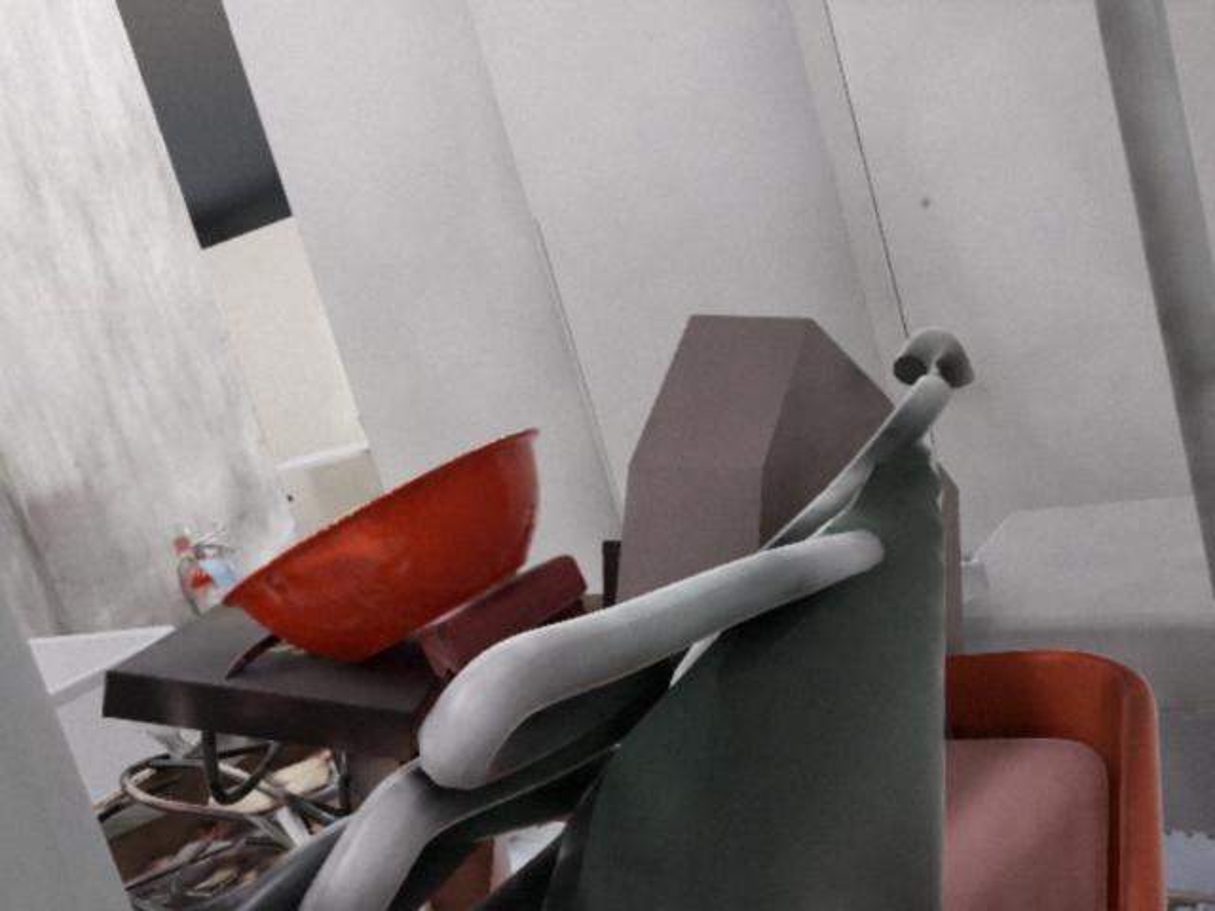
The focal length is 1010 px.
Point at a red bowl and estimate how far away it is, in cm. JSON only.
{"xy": [466, 517], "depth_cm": 40.8}
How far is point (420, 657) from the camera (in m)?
0.480
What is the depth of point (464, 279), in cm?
147.4
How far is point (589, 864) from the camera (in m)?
0.193
